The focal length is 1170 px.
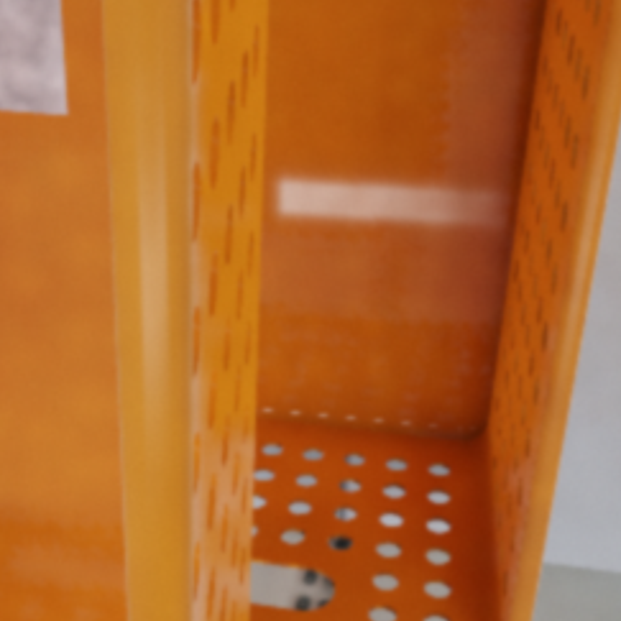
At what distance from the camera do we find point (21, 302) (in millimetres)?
221

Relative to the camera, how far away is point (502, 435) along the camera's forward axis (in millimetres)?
382

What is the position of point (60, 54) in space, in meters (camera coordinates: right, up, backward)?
(-0.042, 0.043, -0.198)

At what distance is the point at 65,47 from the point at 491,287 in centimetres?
23.5

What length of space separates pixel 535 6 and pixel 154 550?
300mm

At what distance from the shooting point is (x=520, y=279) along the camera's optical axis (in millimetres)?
370

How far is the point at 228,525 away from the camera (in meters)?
0.182

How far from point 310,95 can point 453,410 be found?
0.125m

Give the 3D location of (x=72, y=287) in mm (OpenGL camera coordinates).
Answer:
(-45, 4, -218)

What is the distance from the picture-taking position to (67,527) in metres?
0.244

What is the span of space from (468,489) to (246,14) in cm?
27.8

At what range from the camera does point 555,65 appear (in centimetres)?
33.1

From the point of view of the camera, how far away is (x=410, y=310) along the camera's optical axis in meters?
0.414

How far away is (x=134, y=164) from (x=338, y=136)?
0.313 metres

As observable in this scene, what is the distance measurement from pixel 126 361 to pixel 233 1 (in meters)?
0.067

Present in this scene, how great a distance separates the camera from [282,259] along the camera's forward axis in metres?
0.413

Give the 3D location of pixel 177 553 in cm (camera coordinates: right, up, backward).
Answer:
(-1.1, -2.1, -9.8)

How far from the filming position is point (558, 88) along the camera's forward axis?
32.2cm

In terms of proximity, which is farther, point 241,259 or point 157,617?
point 241,259
